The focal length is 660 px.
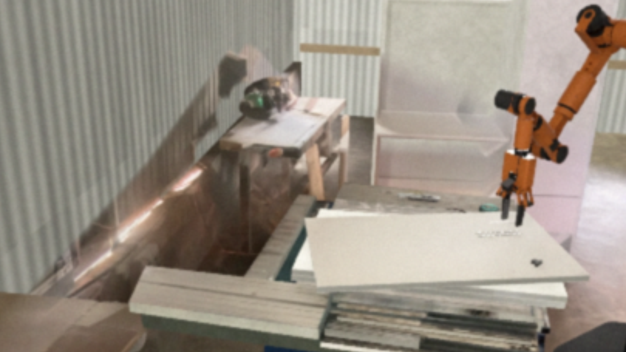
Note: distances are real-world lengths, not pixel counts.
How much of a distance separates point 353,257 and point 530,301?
468mm

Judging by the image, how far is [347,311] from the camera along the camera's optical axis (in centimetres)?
165.0

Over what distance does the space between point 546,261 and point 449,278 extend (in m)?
0.300

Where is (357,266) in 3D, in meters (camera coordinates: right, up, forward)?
(0.117, -0.236, 1.713)

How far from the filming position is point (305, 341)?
1.551 metres

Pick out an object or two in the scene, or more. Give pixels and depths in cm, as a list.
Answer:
- long pale grey slab (272,303): 161.6 cm
- large white board (388,244): 183.1 cm

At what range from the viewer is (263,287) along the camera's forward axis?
168.7 cm

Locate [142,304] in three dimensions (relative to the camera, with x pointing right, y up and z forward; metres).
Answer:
(-0.412, -0.313, 1.603)

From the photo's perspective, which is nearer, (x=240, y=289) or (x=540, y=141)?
(x=240, y=289)

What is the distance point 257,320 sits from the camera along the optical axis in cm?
154.1

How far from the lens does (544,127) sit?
1.787 meters

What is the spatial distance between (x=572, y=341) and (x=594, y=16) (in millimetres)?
1036

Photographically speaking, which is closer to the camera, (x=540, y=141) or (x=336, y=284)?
(x=336, y=284)

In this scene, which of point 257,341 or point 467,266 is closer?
point 257,341

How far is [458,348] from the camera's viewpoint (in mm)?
1514

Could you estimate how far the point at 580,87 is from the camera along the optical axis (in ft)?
6.336

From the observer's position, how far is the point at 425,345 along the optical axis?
4.997 ft

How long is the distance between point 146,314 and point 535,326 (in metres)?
0.944
